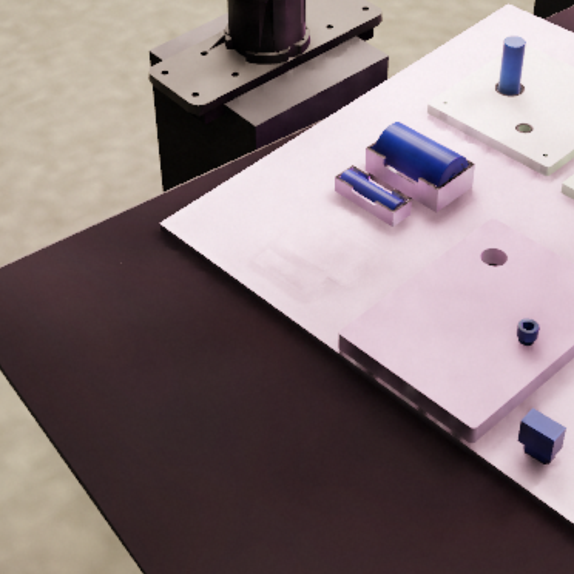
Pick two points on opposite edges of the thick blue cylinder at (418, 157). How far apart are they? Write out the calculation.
Physical size ~ 5.9 cm
Edge pixels: (379, 136), (453, 176)
Apparent size = sqrt((453 - 379)**2 + (176 - 136)**2) = 84 px
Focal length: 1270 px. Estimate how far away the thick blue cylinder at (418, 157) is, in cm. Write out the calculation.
Distance from the camera = focal length * physical size / apparent size = 1270 * 5.9 / 84 = 89.2 cm
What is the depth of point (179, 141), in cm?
109.8
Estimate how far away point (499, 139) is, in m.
0.92
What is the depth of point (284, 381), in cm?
78.3
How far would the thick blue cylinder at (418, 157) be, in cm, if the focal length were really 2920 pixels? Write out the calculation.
Distance from the camera = focal length * physical size / apparent size = 2920 * 5.9 / 84 = 205.1 cm
